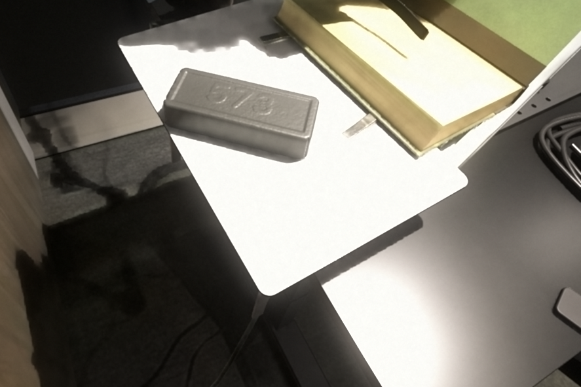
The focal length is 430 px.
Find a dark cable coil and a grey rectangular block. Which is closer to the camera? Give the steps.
Dark cable coil: at (570, 169), depth ≈ 43.3 cm
Grey rectangular block: at (295, 114), depth ≈ 35.1 cm
Comparison: 35.1 < 43.3
Closer: grey rectangular block
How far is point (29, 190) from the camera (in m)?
1.253
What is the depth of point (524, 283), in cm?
36.5
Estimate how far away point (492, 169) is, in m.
0.439
